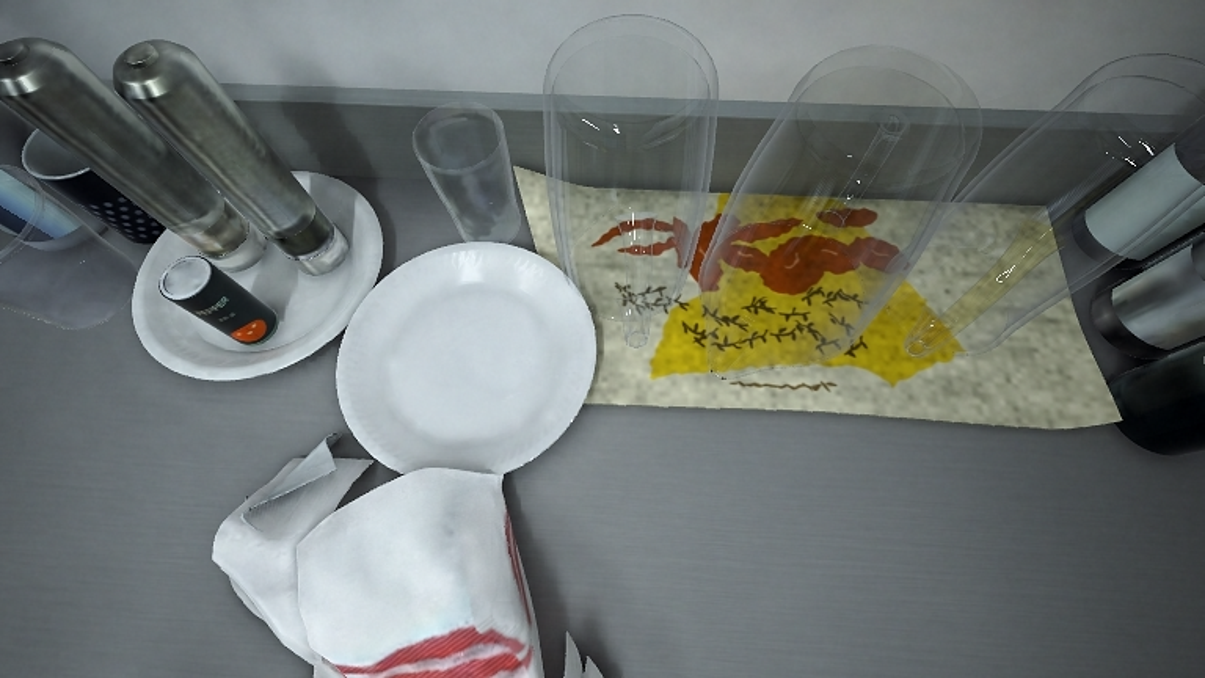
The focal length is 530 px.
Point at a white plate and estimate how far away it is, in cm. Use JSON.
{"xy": [490, 314], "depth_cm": 48.7}
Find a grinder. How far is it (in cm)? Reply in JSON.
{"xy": [141, 80], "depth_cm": 31.6}
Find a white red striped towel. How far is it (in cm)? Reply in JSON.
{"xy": [452, 564], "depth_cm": 35.9}
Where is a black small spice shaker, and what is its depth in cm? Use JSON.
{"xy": [200, 291], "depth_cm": 40.2}
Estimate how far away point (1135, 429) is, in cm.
42.1
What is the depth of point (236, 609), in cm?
39.6
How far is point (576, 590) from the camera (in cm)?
39.6
